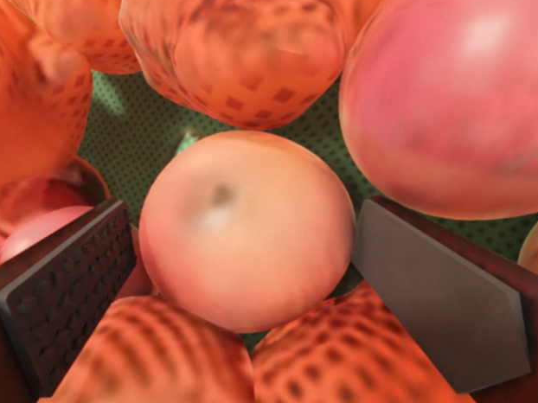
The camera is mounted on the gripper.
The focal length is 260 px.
To grasp the apple at <265, 221>, what opening width is needed in centimetres?
Answer: Best guess: 7.1 cm.
Tell me the distance from the viewpoint to the apple at <265, 221>. Answer in centimetres.
Answer: The depth is 7.4 cm.
